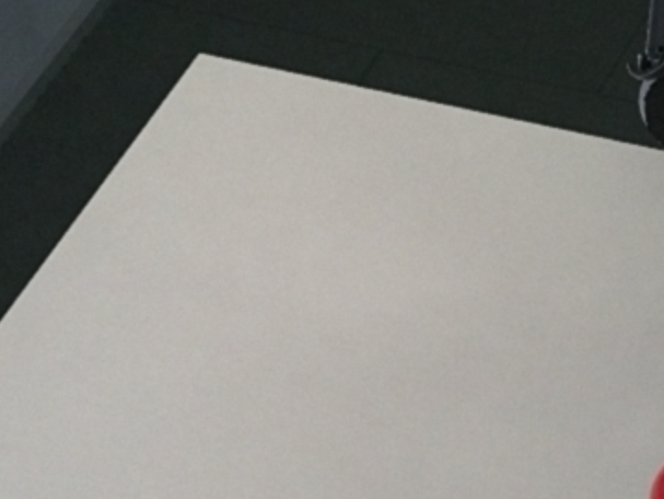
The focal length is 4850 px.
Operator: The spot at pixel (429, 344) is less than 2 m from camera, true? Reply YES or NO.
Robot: NO.
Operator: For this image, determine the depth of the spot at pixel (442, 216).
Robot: Approximately 3.49 m.
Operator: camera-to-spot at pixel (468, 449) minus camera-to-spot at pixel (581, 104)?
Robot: Approximately -1.57 m.
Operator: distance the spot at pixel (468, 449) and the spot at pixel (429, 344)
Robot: Approximately 0.12 m.
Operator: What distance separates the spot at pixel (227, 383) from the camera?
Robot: Approximately 3.35 m.
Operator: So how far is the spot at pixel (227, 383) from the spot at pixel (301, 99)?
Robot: Approximately 0.33 m.
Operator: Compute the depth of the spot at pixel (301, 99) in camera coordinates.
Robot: Approximately 3.61 m.
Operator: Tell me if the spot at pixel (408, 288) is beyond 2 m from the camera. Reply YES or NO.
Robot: YES.
